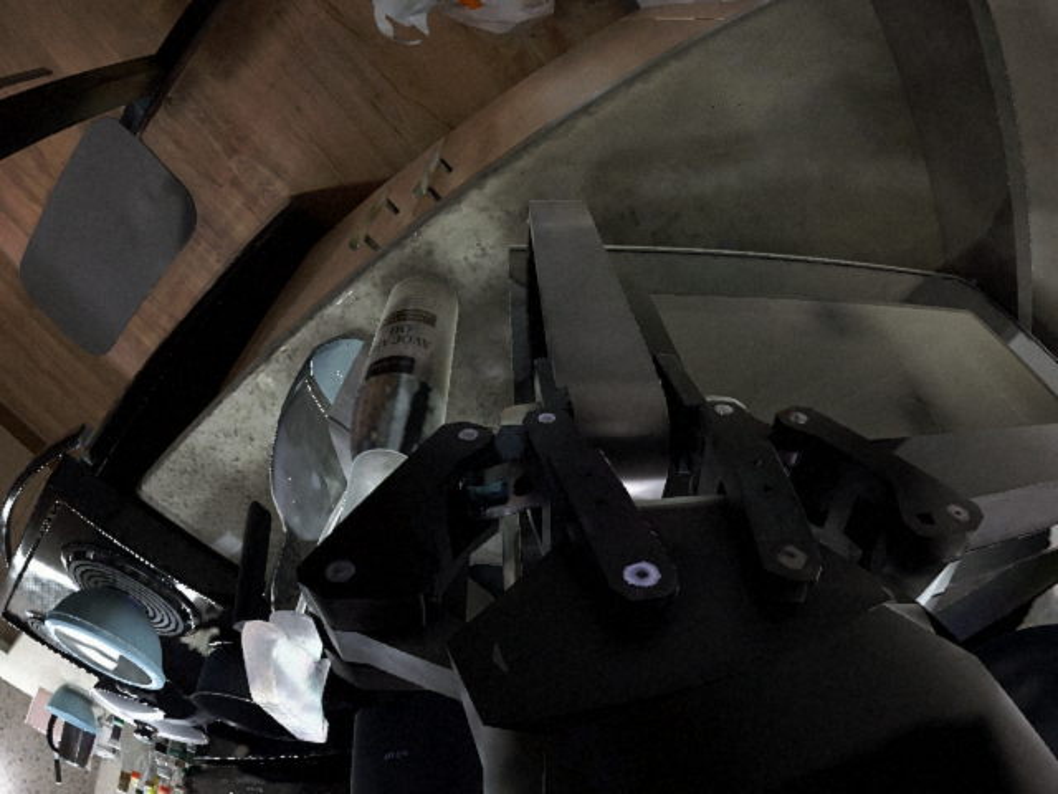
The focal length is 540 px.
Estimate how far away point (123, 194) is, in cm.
106.1
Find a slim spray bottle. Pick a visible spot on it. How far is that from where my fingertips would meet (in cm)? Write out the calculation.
Where the fingertips would meet: at (603, 384), depth ≈ 17.3 cm
Slim spray bottle: at (395, 409), depth ≈ 26.1 cm
Ahead = object depth − fingertip depth = 26.1 − 17.3 = 8.8 cm
Right of the fingertips ≈ -9.0 cm
Down from the fingertips ≈ 1.0 cm
Distance = √(ahead² + right² + down²) = √(8.8² + (-9.0)² + 1.0²) = 12.6 cm
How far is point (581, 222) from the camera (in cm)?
24.8
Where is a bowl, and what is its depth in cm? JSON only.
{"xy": [118, 621], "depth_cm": 48.6}
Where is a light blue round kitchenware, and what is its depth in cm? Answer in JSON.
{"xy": [133, 667], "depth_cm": 49.9}
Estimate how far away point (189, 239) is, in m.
1.169
